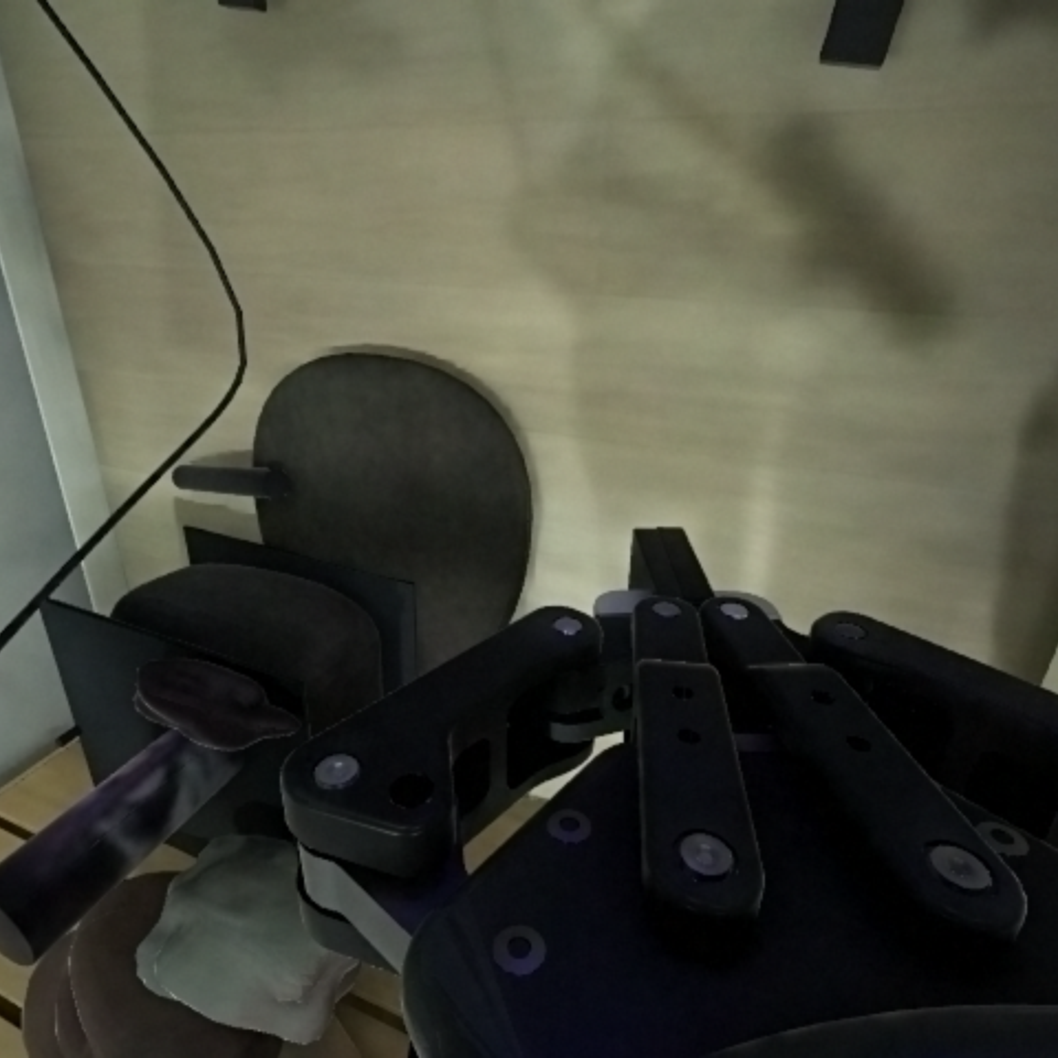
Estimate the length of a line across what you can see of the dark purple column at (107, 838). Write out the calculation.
True span ≈ 12.1 cm
Endpoints: (75, 803), (135, 868)
Apparent span = √((135 − 75)² + (868 − 803)²) = 88 px
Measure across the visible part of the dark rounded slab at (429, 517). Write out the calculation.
True span ≈ 58.0 cm
Endpoints: (275, 387), (520, 593)
Apparent span = √((520 − 275)² + (593 − 387)²) = 320 px
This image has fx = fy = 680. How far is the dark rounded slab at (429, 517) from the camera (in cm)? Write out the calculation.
Distance from the camera = focal length × true span ÷ apparent span = 680 × 58.0 ÷ 320 = 123.2 cm
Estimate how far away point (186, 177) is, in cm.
124.0
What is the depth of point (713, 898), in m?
0.065
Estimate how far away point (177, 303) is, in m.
1.361
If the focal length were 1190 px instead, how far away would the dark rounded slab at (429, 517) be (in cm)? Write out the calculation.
Distance from the camera = focal length × true span ÷ apparent span = 1190 × 58.0 ÷ 320 = 215.7 cm
